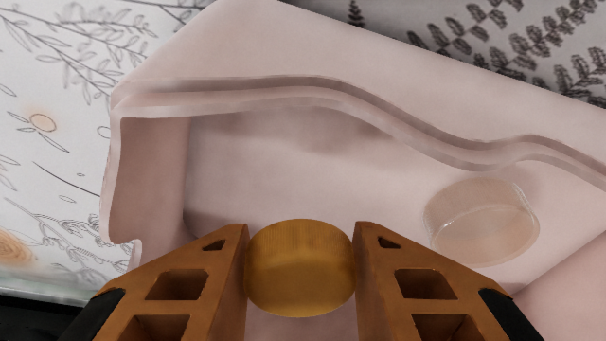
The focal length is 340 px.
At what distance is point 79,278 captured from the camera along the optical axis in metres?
0.197

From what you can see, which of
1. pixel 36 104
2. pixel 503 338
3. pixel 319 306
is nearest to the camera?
pixel 503 338

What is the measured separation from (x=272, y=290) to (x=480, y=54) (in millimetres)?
90

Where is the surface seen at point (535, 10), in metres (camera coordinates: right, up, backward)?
(0.063, 0.043, -0.092)

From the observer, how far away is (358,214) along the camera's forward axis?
0.145 meters

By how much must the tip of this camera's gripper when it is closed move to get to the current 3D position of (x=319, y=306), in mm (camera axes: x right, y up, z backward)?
(5, -18, 8)

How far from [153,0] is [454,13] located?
8.4 cm

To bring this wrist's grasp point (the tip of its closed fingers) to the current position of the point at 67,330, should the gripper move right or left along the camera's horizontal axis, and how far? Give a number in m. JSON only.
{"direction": "left", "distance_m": 0.040}

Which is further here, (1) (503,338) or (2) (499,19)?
(2) (499,19)

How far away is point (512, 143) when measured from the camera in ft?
0.227

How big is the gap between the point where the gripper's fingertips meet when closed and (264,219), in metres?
0.052

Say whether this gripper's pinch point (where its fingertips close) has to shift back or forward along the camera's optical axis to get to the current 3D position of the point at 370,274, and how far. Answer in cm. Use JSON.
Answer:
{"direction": "back", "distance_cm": 2.5}

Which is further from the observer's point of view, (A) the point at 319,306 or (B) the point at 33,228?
(B) the point at 33,228

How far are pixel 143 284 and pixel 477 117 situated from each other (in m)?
0.076

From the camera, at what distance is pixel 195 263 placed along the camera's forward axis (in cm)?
7.6

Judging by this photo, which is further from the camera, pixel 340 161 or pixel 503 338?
pixel 340 161

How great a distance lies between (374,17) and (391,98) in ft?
0.144

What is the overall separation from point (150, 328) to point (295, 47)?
63mm

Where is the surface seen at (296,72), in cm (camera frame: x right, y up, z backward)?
(-0.1, 1.7, -5.9)

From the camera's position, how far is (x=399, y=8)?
0.093 m

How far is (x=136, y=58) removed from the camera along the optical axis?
0.106 meters

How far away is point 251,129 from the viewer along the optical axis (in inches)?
4.64

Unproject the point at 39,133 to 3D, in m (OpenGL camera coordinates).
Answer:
(-0.099, 0.014, -0.127)

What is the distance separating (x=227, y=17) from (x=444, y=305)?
72mm

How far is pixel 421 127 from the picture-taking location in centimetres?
6.1

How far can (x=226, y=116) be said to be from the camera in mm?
115

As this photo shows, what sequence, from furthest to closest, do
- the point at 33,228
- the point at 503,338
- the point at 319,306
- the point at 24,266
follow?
the point at 24,266 > the point at 33,228 > the point at 319,306 > the point at 503,338
